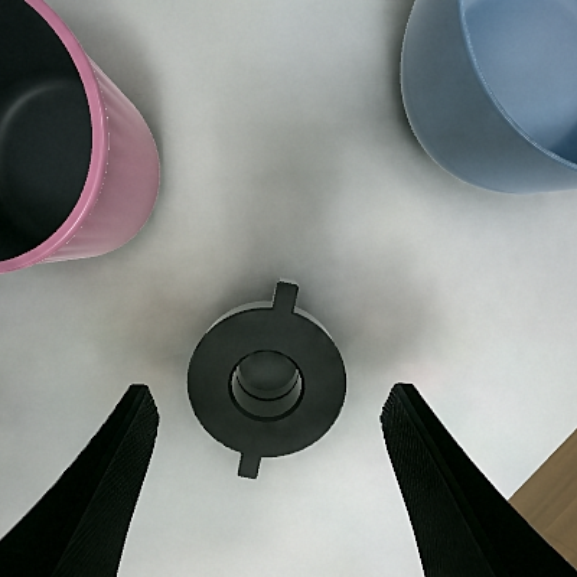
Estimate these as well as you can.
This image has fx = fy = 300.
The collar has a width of 7 cm.
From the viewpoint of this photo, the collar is 13 cm away.
